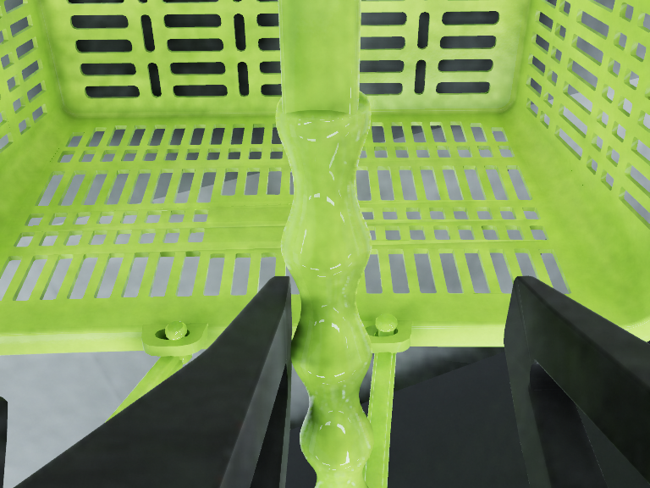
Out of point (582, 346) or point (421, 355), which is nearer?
point (582, 346)

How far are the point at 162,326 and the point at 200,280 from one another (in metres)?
0.03

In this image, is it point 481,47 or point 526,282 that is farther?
point 481,47

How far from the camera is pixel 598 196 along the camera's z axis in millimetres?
326

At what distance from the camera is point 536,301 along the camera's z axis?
100mm

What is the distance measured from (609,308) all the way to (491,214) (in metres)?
0.08

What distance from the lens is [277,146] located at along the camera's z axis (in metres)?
0.39

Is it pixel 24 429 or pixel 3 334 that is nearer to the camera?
pixel 3 334

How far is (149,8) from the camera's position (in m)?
0.39

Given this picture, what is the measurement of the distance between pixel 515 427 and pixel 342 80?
1.313 feet

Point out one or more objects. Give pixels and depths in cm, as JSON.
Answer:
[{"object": "green basket", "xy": [329, 250], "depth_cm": 8.6}]

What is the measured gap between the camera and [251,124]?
0.41 meters

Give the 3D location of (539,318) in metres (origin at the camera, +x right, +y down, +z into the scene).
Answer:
(0.031, 0.011, 0.098)

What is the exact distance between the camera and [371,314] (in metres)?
0.29

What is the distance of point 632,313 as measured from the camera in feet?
0.95

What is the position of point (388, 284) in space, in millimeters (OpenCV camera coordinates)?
(28, 18, 303)

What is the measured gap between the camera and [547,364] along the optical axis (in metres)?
0.10

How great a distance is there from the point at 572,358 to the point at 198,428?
50 mm
